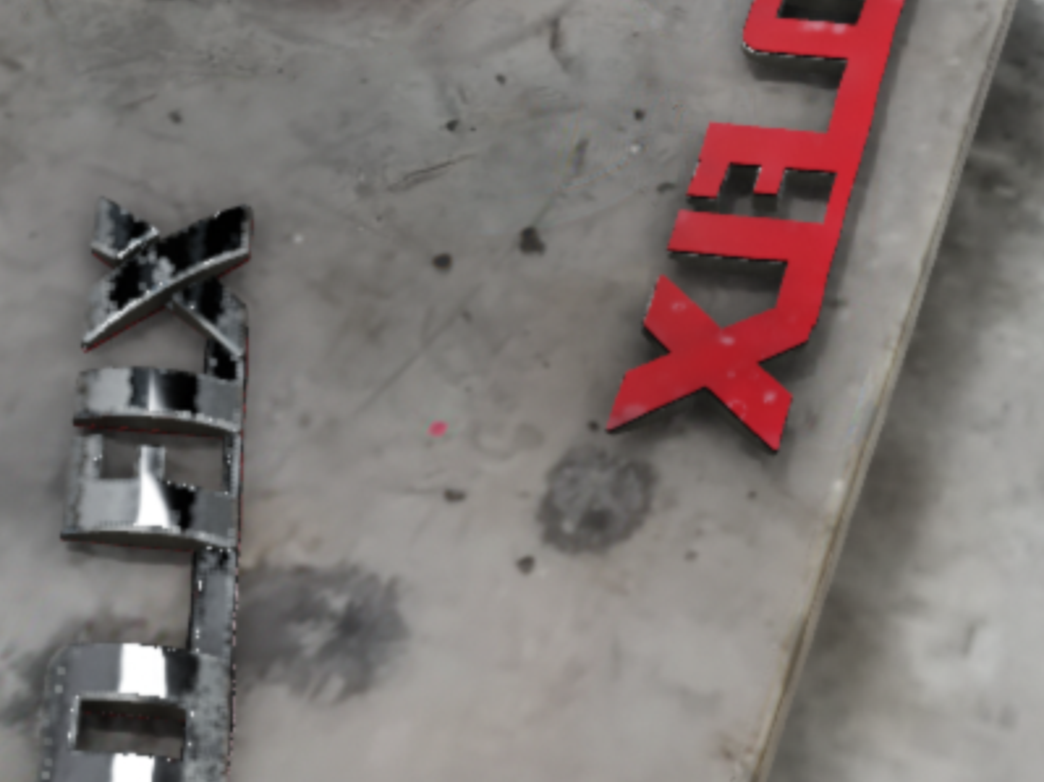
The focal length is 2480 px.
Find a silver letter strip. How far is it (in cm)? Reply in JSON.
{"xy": [194, 676], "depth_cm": 48.3}
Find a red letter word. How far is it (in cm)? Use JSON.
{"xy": [697, 357], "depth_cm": 54.1}
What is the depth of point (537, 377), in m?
0.55
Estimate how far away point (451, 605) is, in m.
0.50
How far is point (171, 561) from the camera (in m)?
0.51
